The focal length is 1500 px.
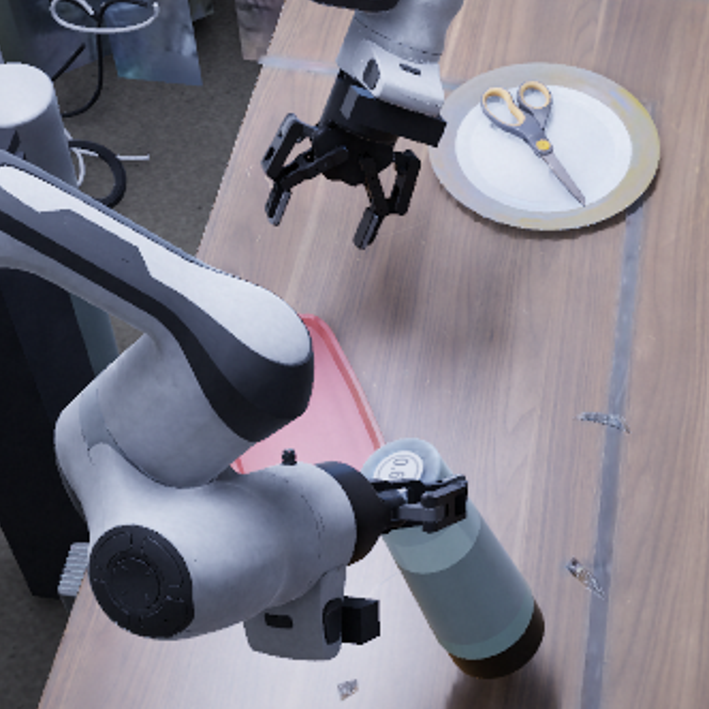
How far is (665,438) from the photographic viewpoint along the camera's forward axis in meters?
1.472

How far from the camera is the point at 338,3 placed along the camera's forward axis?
1.303 metres

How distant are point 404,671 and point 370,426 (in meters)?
0.259

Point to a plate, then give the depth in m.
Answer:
(592, 124), 1.728 m

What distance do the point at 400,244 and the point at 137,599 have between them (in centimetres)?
82.4

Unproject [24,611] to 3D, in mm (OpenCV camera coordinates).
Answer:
(-511, 399, 2371)

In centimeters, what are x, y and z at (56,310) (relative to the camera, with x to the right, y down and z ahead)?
(-37.5, -5.5, 191.8)

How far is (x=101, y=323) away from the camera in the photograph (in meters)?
2.467

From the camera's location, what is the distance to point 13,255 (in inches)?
33.32

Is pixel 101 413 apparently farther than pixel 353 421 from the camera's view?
No

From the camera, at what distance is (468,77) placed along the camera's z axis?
1787mm

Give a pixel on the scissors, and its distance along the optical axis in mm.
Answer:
[530, 118], 1717 mm

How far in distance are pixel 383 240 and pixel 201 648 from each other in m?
0.506

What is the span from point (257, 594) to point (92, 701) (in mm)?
491

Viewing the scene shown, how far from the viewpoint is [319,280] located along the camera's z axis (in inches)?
63.44

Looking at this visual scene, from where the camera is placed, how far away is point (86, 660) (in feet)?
4.471

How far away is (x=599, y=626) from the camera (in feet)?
4.449

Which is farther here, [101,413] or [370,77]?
[370,77]
